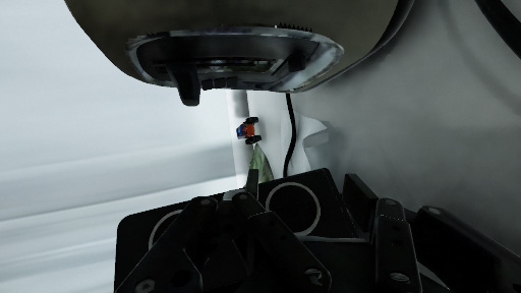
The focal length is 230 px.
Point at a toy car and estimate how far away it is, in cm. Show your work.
Pixel: (247, 129)
Opposite edges: (246, 119), (250, 144)
Size in pixels = √((250 − 246)² + (144 − 119)²) = 25 px
Actual size ≈ 5.4 cm
Depth = focal length × actual size ÷ size in pixels = 230 × 5.4 ÷ 25 = 49.7 cm
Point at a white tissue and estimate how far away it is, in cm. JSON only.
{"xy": [304, 130], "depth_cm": 28.6}
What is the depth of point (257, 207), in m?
0.108
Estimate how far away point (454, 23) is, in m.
0.118
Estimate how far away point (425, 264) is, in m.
0.111
